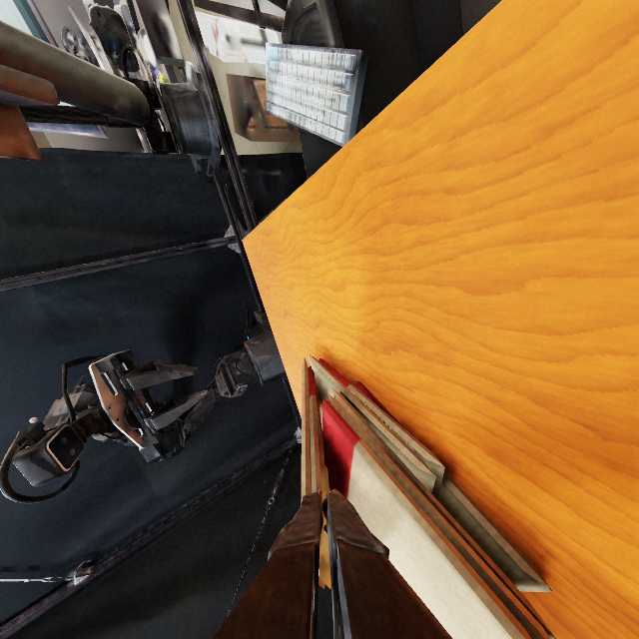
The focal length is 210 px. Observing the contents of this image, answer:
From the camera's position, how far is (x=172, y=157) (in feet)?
1.820

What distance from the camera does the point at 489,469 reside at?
0.068 m

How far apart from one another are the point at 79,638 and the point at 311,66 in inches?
55.14

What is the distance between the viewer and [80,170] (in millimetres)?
510

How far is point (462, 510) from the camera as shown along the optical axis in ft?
0.256

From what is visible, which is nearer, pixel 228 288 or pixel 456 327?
pixel 456 327

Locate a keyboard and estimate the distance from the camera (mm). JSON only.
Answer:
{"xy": [311, 85], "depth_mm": 497}

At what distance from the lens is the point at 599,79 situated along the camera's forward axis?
3.0 centimetres

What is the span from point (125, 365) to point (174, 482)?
53.8 centimetres

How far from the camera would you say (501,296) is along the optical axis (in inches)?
1.90

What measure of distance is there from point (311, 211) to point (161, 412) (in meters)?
0.371

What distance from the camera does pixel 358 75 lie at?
0.395 meters

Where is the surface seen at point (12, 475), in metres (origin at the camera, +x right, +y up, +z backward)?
(-0.693, -0.353, -0.474)

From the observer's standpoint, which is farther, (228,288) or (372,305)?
(228,288)

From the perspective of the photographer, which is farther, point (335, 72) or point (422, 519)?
point (335, 72)

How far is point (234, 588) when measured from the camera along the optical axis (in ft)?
1.619

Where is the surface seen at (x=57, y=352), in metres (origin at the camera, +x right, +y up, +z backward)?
(-0.585, -0.075, -0.469)

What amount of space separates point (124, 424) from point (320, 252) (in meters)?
0.397
